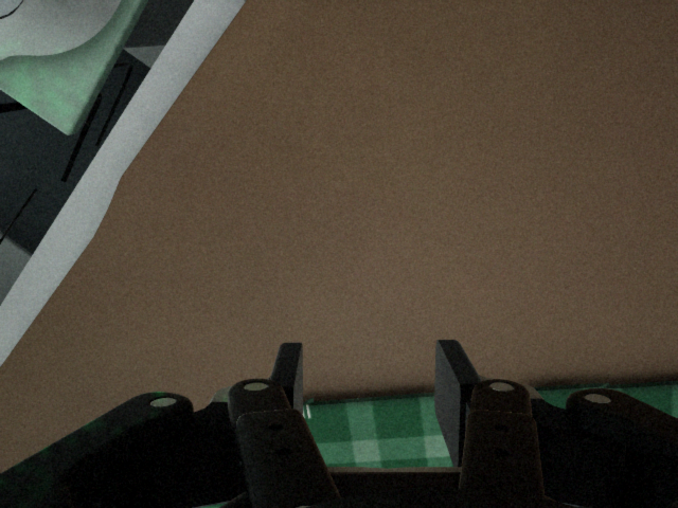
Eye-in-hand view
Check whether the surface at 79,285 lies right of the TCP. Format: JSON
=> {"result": false}
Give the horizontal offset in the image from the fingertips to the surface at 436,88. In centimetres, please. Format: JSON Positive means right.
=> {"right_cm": 3.8}
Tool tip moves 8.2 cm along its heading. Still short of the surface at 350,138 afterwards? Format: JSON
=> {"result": true}
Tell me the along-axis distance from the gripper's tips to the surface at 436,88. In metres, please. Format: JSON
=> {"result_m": 0.144}
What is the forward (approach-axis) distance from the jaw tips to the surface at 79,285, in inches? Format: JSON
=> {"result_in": 7.1}
